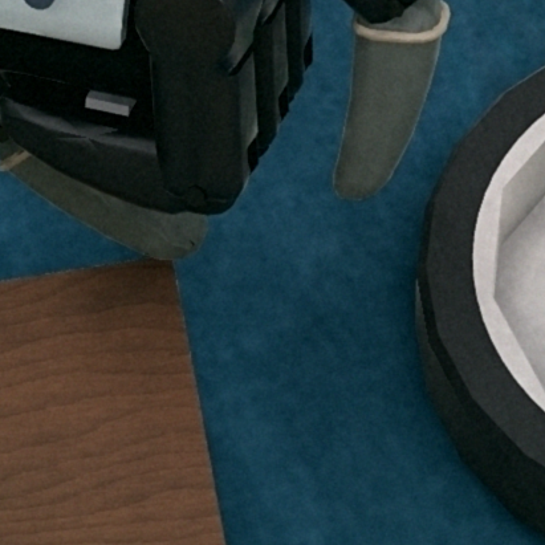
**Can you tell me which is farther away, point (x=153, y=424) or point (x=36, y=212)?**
Point (x=36, y=212)

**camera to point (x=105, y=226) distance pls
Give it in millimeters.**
Approximately 622 mm

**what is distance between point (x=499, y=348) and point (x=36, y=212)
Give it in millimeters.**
Approximately 125 mm

